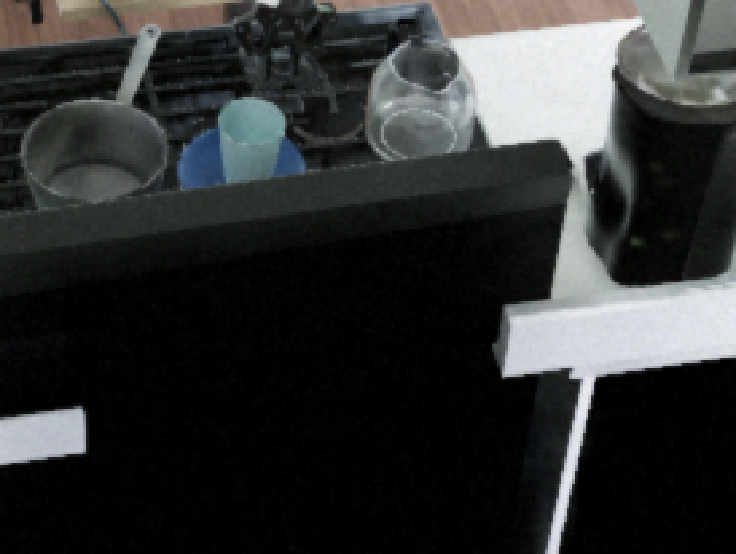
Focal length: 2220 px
Prompt: Check whether the distance from the camera to the glass coffee kettle at pixel (406,87) is below 4 meters.
Response: yes

Prompt: Let me check the distance from the black coffee maker at pixel (705,154) to the light teal cup at pixel (256,133). In m, please. No need to be exact. Reply in plain English.
Response: Between the black coffee maker at pixel (705,154) and the light teal cup at pixel (256,133), the distance is 0.6 meters.

Prompt: How far is the black coffee maker at pixel (705,154) from where the picture was taken? In m, please. No need to be exact. Reply in plain English.
Response: From where the picture was taken, the black coffee maker at pixel (705,154) is about 2.8 meters away.

Prompt: What distance separates the light teal cup at pixel (256,133) from the camera? In m, please. No need to be exact. Reply in plain English.
Response: From the lens, the light teal cup at pixel (256,133) is about 3.0 meters away.

Prompt: I need to know: is the steel saucepan at pixel (65,138) over 2 meters from the camera?
Response: yes

